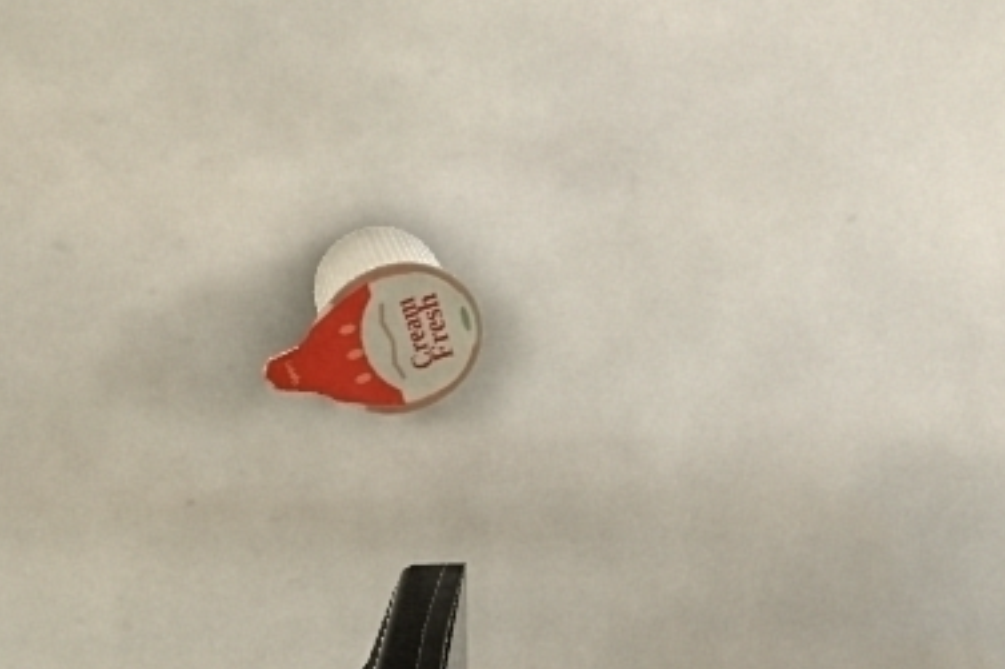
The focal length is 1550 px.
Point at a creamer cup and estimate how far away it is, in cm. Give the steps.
Location: (379, 355)
Endpoints: (348, 404), (431, 252)
Span in the image = √((431 − 348)² + (404 − 252)²) = 173 px
True span ≈ 3.6 cm
Distance from the camera = focal length × true span ÷ span in the image = 1550 × 3.6 ÷ 173 = 32.3 cm
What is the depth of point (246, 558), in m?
0.36
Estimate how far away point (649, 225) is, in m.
0.36
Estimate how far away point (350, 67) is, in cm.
31.9
